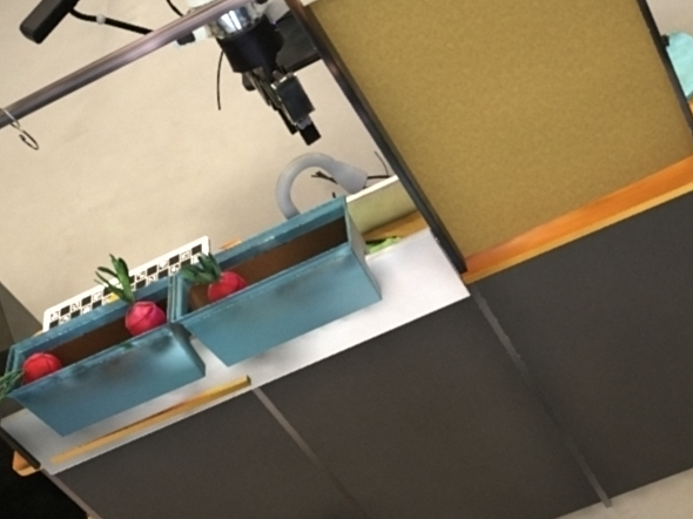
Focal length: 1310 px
In the depth comparison of the spot at pixel (177, 101) and the grey faucet at (343, 175), the closer one is the grey faucet at (343, 175).
The depth of the teal planter box at (297, 262) is 5.7 feet.
Taking depth into account, the spot at pixel (174, 328) and the spot at pixel (193, 315) are 0.2 feet apart.
From the lens, the red radish toy at (138, 316) is about 5.6 feet away.
The 3D distance between the grey faucet at (343, 175) and the red radish toy at (138, 316) comes to 1.1 feet.
